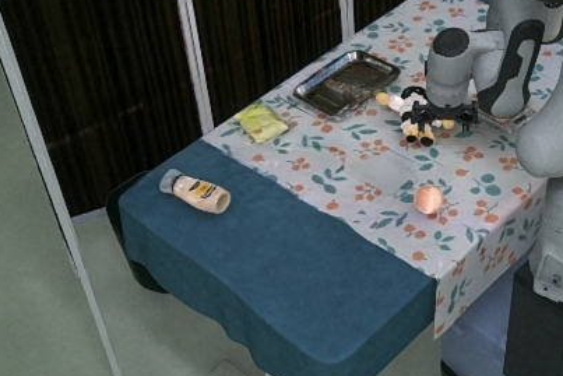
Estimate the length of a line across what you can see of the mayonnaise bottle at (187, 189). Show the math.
True size ≈ 16.1 cm
Opposite edges: (162, 179), (228, 205)
Apparent size = sqrt((228 - 162)^2 + (205 - 179)^2) = 71 px
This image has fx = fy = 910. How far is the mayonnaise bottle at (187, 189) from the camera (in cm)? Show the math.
Depth = focal length * true size / apparent size = 910 * 16.1 / 71 = 206.4 cm
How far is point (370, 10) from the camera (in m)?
2.90
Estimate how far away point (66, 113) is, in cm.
253.5
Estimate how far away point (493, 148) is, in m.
2.11
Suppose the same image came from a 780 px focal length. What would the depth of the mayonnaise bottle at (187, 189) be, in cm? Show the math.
Depth = focal length * true size / apparent size = 780 * 16.1 / 71 = 176.9 cm
